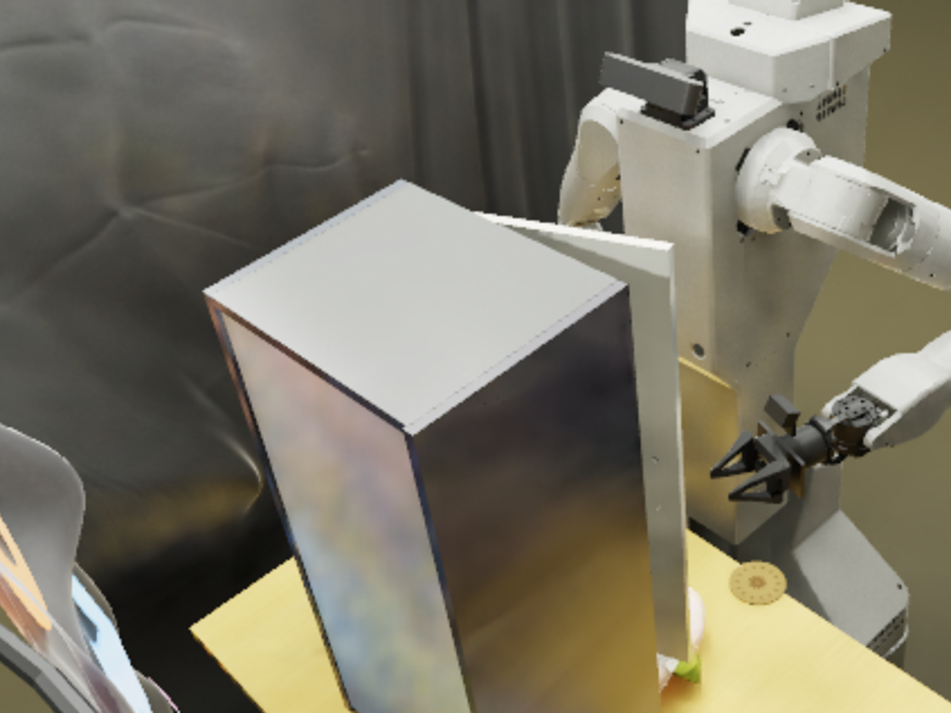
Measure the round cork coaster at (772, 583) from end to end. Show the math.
Physical size ≈ 9.9 cm
Edges: (728, 583), (786, 583)
Apparent size = 786 - 728 = 58 px
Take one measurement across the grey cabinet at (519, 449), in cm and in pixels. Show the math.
Physical size ≈ 54.6 cm
Edges: (260, 462), (680, 442)
Apparent size = sqrt((680 - 260)^2 + (462 - 442)^2) = 420 px
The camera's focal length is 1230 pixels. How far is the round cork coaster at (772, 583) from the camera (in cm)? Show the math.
Depth = focal length * physical size / apparent size = 1230 * 9.9 / 58 = 209.9 cm
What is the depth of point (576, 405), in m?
1.358
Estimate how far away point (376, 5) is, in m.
2.170
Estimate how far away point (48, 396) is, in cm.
209.3
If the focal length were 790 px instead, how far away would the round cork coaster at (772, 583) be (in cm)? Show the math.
Depth = focal length * physical size / apparent size = 790 * 9.9 / 58 = 134.8 cm
